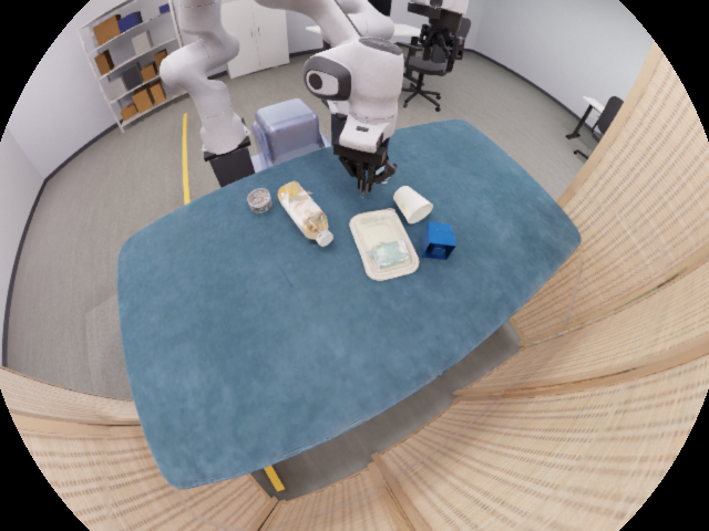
**How far from the camera would you say the white paper cup at (406, 202) is?**
23.5 inches.

**So how far away from us is the blue block at (435, 239) in this picture?**
20.9 inches.

**In this picture, how far from the camera is the drink bottle at (310, 228)?**
21.5 inches.

**What's the camera's distance to the white rectangular container lid at (366, 238)?**
23.5 inches.

**How far is the green tissue packet at (397, 253) from where the picture was taken?**
21.9 inches.

